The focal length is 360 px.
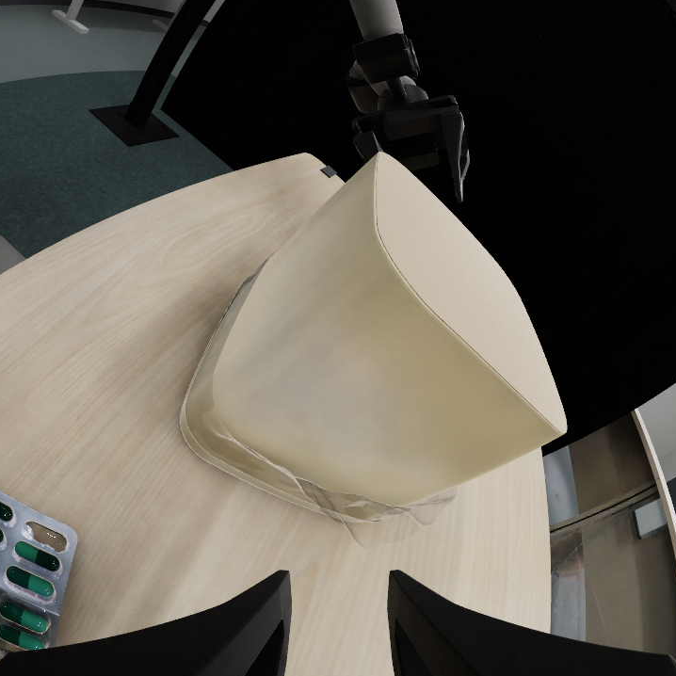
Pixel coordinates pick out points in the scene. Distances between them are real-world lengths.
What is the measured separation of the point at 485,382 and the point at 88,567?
184mm

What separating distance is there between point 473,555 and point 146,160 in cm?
158.8

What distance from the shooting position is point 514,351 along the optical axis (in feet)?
0.47

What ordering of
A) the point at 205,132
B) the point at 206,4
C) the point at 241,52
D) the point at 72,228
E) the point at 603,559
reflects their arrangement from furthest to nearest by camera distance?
the point at 205,132 → the point at 241,52 → the point at 603,559 → the point at 206,4 → the point at 72,228

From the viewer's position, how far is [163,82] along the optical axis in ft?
3.79

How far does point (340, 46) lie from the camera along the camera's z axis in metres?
1.14

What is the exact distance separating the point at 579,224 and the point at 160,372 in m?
1.52

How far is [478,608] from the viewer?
0.24 m

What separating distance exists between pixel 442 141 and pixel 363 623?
0.42 metres

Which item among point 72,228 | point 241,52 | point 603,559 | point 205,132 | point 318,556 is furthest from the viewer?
point 205,132

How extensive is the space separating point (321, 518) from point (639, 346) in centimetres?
158.0

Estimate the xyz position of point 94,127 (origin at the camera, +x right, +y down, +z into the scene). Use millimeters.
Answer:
(-1021, -878, 1092)

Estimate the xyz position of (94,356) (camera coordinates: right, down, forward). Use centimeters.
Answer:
(-13.5, 1.0, 16.9)

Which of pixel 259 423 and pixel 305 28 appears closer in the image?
pixel 259 423

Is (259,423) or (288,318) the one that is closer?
(288,318)

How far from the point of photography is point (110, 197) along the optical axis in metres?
0.99

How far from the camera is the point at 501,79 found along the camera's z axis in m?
1.03

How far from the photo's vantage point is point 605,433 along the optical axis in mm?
1440

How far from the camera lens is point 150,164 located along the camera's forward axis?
1208 mm

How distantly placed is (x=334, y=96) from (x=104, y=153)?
965 mm

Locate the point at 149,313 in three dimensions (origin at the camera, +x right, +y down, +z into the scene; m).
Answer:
(-0.120, -0.016, 0.208)

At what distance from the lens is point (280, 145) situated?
1.45m
